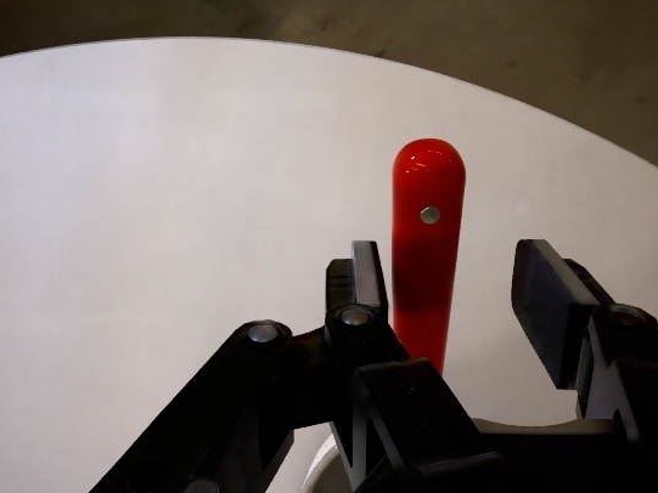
(1) how much further forward from the jaw tips to the spot at pixel x=264, y=176
[cm]
Solution: 16.0 centimeters.
(2) You're trying to reach the spot at pixel x=175, y=345. Move left or right?
Solution: Left.
(3) How far are you from the spot at pixel x=96, y=330? Measure from the fingertips. [cm]
Solution: 20.5 centimeters.
(4) Up-down offset from the TCP line to the spot at pixel x=175, y=345, per the wrist camera (cm)?
Solution: 9.7 centimeters down.
(5) Do we move right or left to line up with the spot at pixel x=264, y=176?
Solution: Left.
(6) From the fingertips, how far forward (along the gripper axis) is the spot at pixel x=175, y=345 (cm)?
Solution: 10.7 centimeters.
